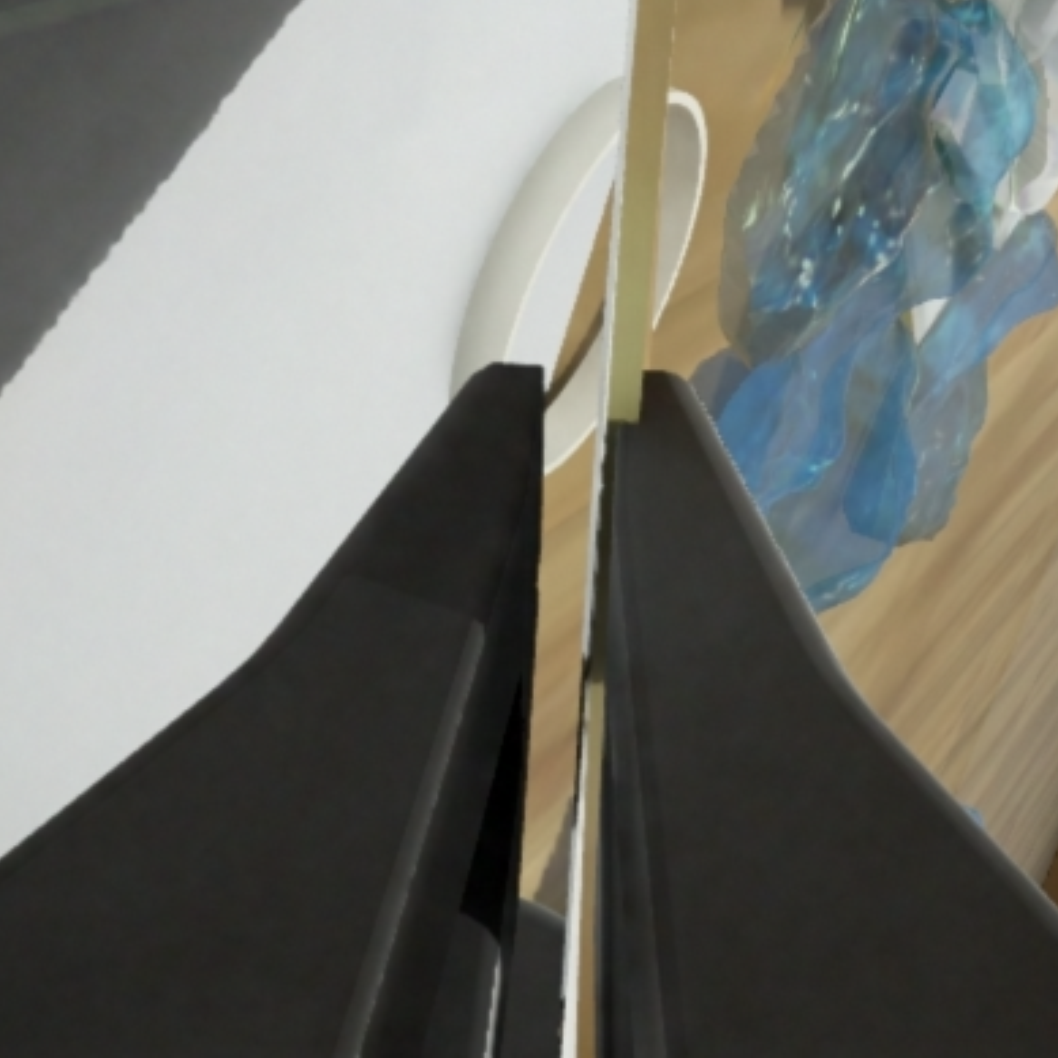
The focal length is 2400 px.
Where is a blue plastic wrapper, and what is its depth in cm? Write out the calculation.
Pixel: (811, 232)
Opposite edges: (746, 363), (928, 0)
Size in pixels = √((928 − 746)² + (363 − 0)²) = 406 px
True size ≈ 9.7 cm
Depth = focal length × true size / size in pixels = 2400 × 9.7 / 406 = 57.3 cm
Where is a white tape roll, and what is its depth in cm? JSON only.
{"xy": [520, 267], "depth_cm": 42.0}
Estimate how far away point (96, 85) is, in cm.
28.9
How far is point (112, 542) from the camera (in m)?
0.34
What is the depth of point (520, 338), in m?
0.46
